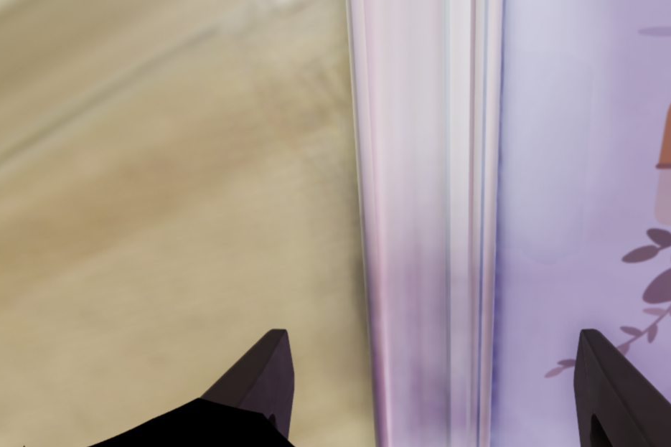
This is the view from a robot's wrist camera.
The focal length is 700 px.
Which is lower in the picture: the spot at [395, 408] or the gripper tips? In the picture, the spot at [395, 408] appears lower than the gripper tips.
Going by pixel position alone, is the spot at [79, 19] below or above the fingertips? In the shot, the spot at [79, 19] is above the fingertips.
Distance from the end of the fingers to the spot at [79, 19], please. The spot at [79, 19] lies roughly 3.7 in from the fingertips.
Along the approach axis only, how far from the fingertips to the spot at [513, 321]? For the fingertips to be even with the spot at [513, 321], the arm must advance 0.8 in.
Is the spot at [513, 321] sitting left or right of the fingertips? For alignment with the spot at [513, 321], the direction of travel is right.
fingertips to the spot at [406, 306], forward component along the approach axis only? The forward distance from the fingertips along the tool axis to the spot at [406, 306] is 0.6 in.
